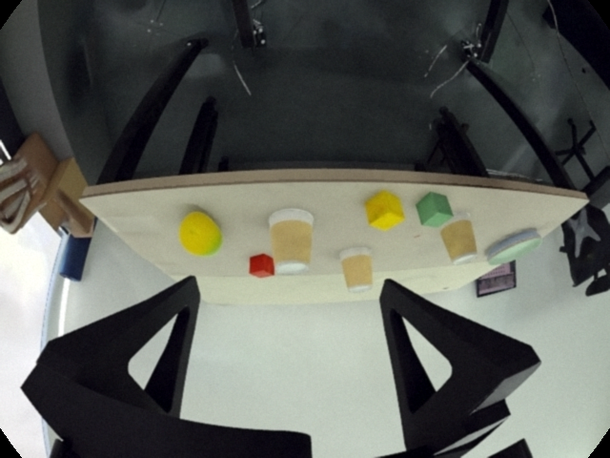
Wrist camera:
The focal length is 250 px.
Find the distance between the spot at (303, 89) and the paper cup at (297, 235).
~0.862 metres

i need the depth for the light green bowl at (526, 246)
~0.564 metres

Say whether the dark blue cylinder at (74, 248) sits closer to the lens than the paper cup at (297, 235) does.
no

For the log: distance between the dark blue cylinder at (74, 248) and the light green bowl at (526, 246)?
~1.943 metres

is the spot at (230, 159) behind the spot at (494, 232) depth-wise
yes

